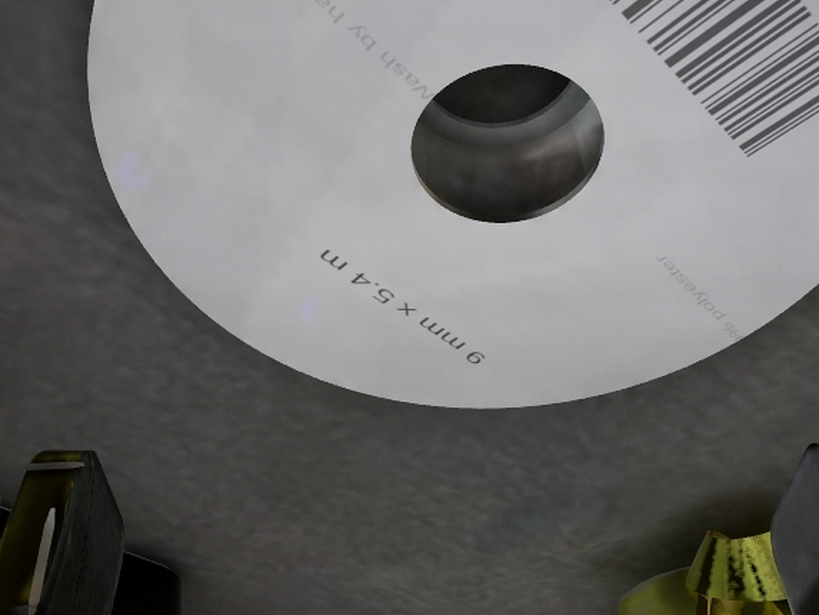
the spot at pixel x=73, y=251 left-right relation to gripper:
left
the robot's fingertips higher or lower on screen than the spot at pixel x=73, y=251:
lower
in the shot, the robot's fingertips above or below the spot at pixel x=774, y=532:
above
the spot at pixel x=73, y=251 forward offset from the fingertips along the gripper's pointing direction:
18 mm
